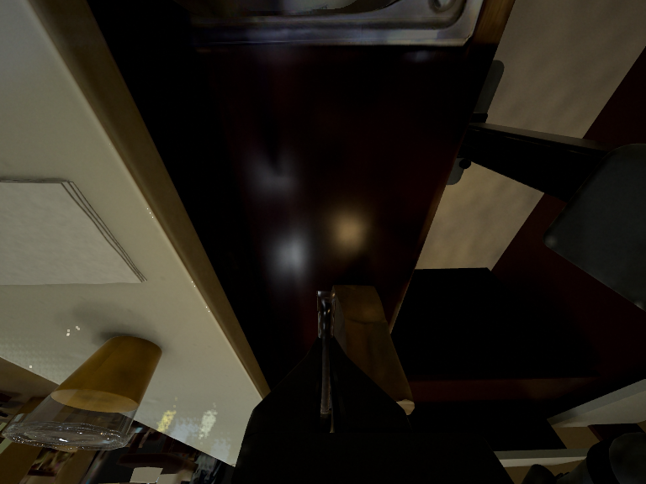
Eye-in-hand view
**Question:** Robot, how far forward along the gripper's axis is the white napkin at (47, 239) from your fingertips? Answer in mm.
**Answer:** 20 mm.

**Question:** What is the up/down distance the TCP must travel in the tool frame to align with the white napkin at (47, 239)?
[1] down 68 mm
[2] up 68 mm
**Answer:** 2

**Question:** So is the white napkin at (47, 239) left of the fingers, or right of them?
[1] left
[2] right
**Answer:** 1

